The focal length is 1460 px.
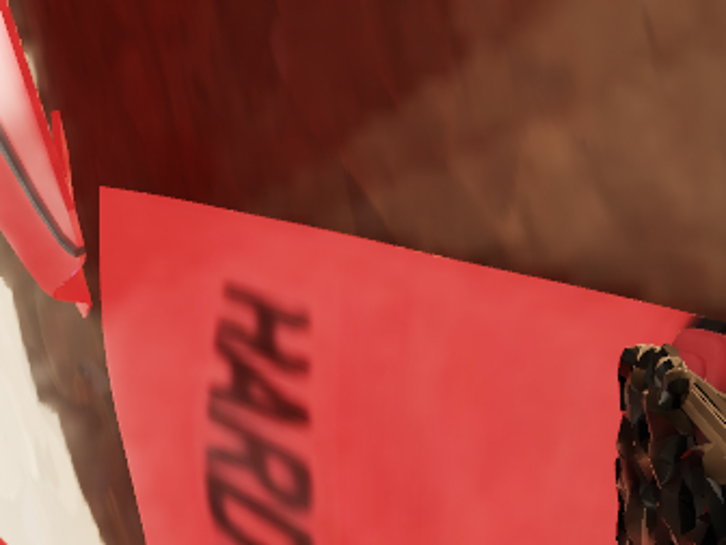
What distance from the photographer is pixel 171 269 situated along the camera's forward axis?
243 millimetres

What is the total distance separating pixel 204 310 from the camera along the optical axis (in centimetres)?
23.1

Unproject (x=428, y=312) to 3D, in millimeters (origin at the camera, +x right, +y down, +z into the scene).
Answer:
(8, 5, 176)

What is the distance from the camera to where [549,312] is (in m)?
0.157

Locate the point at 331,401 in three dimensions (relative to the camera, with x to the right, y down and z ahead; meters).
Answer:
(-0.004, 0.018, 0.200)

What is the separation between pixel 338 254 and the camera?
0.649ft

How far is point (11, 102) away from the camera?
114mm

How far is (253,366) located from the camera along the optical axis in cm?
21.8

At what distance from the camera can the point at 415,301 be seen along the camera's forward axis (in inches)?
7.05

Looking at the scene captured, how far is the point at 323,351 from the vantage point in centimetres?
20.1

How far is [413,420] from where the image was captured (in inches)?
6.98

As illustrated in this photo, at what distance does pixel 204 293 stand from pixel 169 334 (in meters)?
0.014

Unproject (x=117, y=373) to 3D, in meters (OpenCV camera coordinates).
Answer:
(-0.045, 0.019, 0.268)

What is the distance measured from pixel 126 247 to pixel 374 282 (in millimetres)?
85

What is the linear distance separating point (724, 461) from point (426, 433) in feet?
0.304
